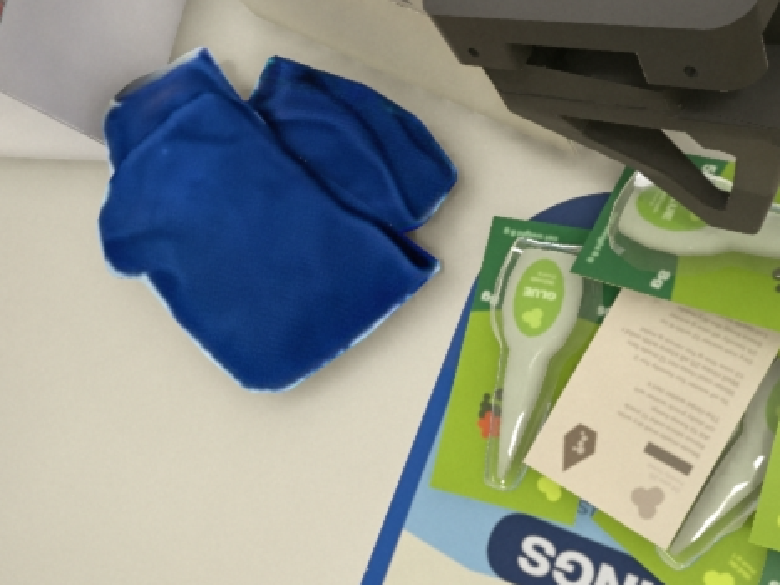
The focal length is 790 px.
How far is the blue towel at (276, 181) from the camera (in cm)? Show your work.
Actual size ≈ 12.4 cm
Edge pixels: (167, 308), (362, 83)
Size in pixels = √((362 - 167)² + (308 - 83)²) = 298 px
Depth = focal length · actual size / size in pixels = 790 · 12.4 / 298 = 32.9 cm
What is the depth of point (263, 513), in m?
0.34
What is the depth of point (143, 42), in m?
0.37
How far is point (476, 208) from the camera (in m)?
0.33
